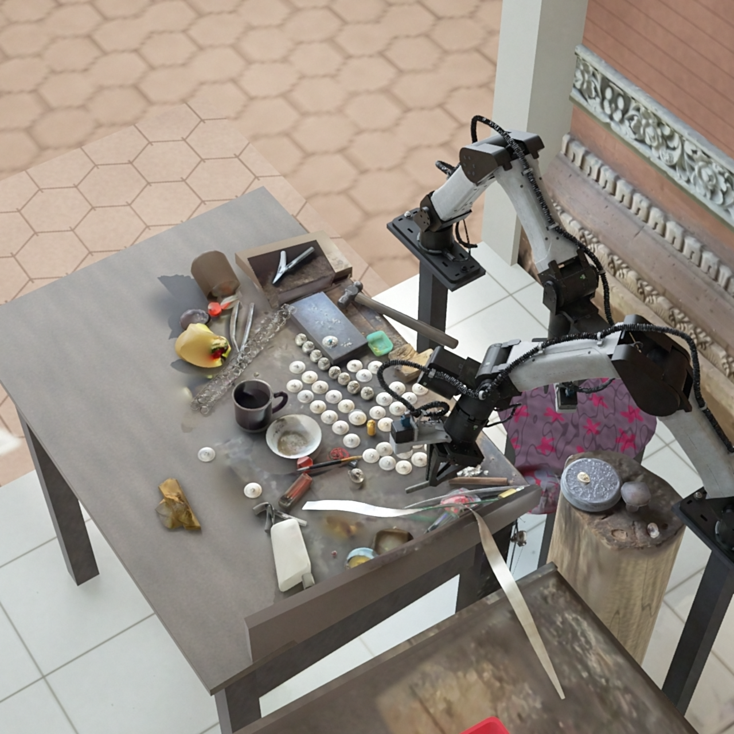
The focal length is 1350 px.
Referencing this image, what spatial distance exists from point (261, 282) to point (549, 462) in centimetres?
67.9

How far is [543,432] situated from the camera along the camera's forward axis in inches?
107.31

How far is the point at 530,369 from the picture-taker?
6.533 feet

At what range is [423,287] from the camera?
2654mm

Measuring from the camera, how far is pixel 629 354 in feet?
6.178

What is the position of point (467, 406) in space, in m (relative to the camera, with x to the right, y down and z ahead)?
(0.156, 0.062, 2.099)

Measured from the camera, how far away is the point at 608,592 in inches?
95.91

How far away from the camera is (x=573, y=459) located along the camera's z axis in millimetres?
2494

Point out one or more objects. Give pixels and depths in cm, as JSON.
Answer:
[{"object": "grey steel slab", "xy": [323, 314], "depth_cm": 246.6}, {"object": "long silver strip", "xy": [500, 574], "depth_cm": 207.8}, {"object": "ball peen hammer", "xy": [350, 291], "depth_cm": 249.8}, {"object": "white plastic bottle", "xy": [292, 567], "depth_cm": 211.5}, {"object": "round grey metal block", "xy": [605, 487], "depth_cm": 242.6}]

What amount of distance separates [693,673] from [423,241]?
0.934 m

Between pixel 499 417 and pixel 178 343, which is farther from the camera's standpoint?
pixel 499 417

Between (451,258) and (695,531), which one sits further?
(451,258)

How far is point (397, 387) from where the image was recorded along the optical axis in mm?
2371

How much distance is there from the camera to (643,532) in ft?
7.788

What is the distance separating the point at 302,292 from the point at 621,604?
0.818m

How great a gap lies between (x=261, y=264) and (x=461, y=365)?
58.7 cm

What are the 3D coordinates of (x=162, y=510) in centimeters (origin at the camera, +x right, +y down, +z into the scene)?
(-33.3, 23.4, 220.4)

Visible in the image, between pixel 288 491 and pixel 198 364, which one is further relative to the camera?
pixel 198 364
